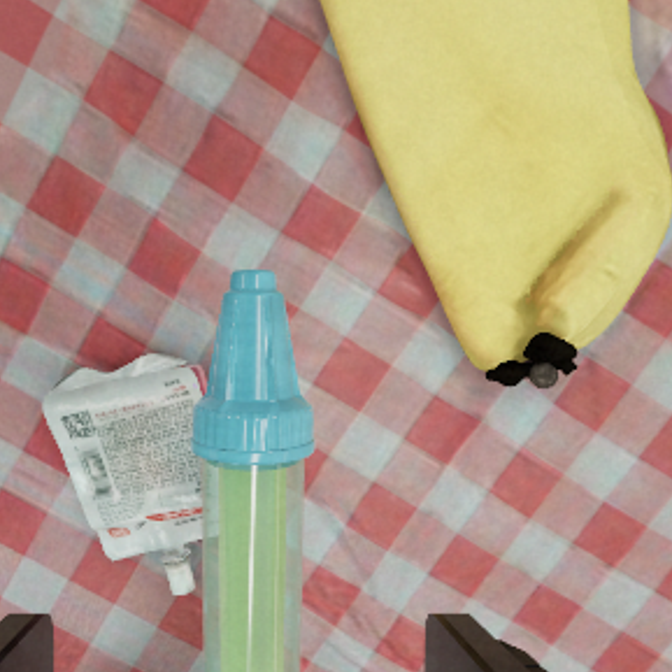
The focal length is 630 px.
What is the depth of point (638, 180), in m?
0.30
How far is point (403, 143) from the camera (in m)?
0.32
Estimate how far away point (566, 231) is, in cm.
31.6
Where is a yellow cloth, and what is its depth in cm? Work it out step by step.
Location: (526, 180)
Edge pixels: (367, 137), (641, 88)
Span in the image = √((641 − 367)² + (137 − 88)²) = 278 px
Physical span ≈ 13.4 cm
Depth = focal length × physical span ÷ span in the image = 630 × 13.4 ÷ 278 = 30.4 cm
